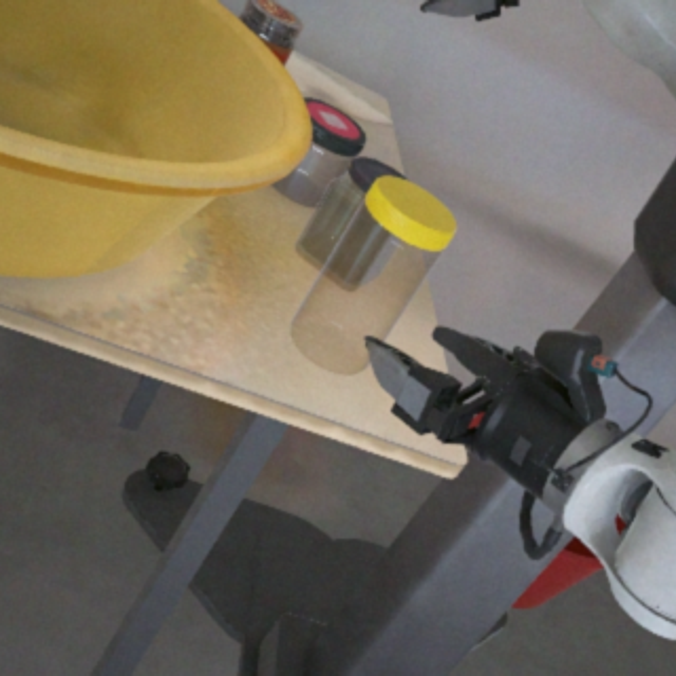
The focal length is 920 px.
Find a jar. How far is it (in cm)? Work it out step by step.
Location: (377, 282)
Opposite edges: (321, 269), (399, 320)
Size in the image = √((399 − 321)² + (320 − 269)²) = 93 px
True size ≈ 7.3 cm
Distance from the camera = focal length × true size ÷ size in the image = 920 × 7.3 ÷ 93 = 72.2 cm
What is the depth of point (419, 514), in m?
1.090
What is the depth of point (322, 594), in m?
1.431
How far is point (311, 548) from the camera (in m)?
1.495
